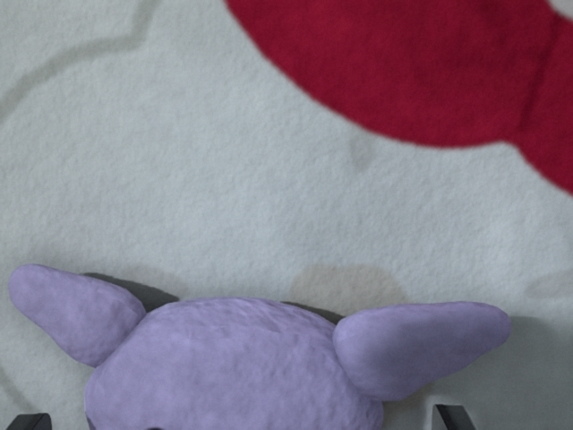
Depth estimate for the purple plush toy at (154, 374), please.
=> 14 centimetres
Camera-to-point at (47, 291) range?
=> 15 centimetres
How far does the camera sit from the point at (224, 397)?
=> 14 centimetres
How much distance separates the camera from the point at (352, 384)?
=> 15 centimetres
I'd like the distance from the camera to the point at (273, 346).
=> 14 centimetres
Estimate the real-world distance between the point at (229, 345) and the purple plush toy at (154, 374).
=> 2 centimetres
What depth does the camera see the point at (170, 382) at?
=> 14 centimetres
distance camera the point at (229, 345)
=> 14 centimetres
